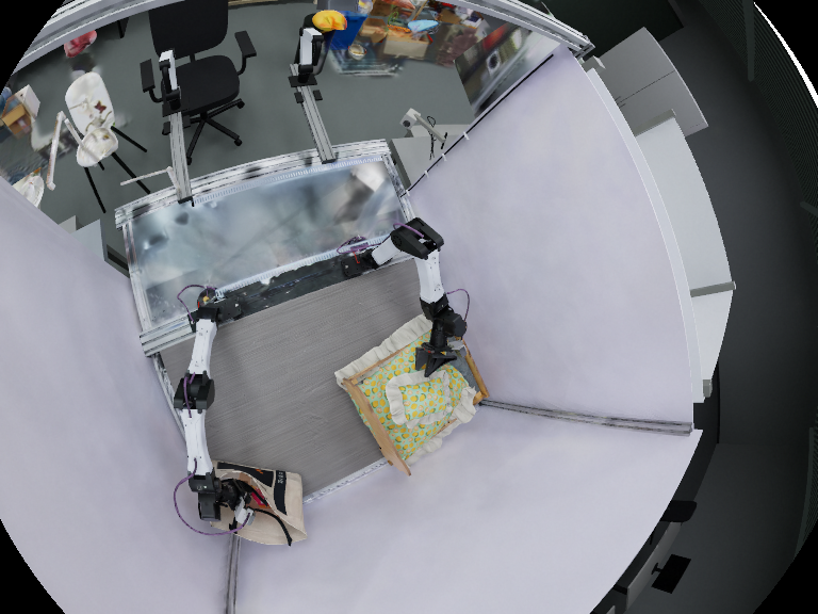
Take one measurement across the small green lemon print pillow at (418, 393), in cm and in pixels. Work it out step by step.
Actual size ≈ 19.1 cm
Edge pixels: (414, 372), (425, 424)
Apparent size = sqrt((425 - 414)^2 + (424 - 372)^2) = 53 px
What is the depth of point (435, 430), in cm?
113.2
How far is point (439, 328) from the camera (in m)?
1.035
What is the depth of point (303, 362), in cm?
109.4
